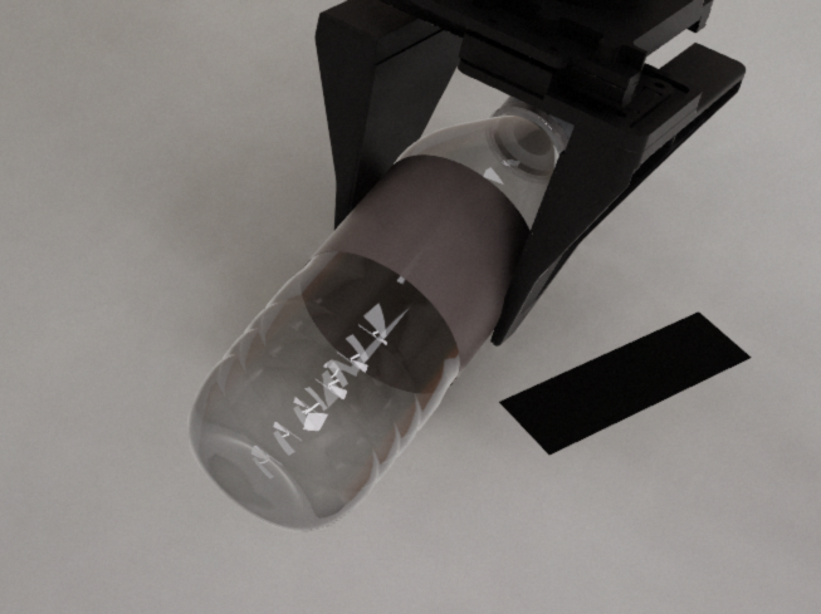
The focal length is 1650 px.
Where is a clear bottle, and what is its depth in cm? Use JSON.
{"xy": [269, 446], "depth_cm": 44.5}
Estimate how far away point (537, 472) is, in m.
0.530
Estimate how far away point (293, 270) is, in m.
0.593
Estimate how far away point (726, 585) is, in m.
0.501
